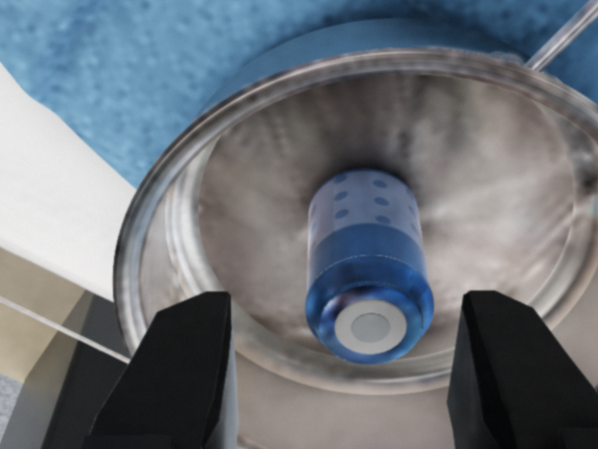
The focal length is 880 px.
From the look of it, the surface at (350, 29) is 15 cm from the camera.
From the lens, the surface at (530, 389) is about 12 cm away.
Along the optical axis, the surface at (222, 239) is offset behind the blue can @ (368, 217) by 3 cm.
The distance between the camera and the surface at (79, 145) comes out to 18 cm.
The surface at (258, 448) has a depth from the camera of 18 cm.
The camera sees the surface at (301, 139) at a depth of 17 cm.
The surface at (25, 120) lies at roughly 18 cm from the camera.
